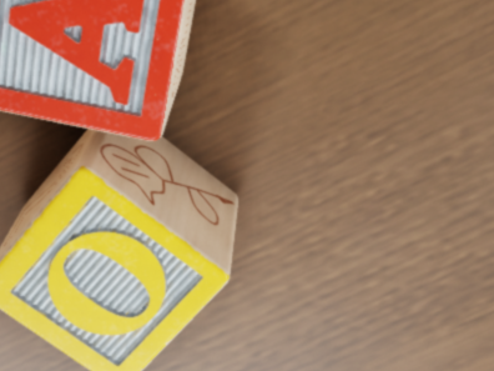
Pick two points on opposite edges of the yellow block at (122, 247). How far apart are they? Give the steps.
Actual size ≈ 4.0 cm
Edge pixels: (49, 342), (191, 158)
Size in the image = √((191 − 49)² + (342 − 158)²) = 232 px
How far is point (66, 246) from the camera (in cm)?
15.2
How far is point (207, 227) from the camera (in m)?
0.161
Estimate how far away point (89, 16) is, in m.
0.137
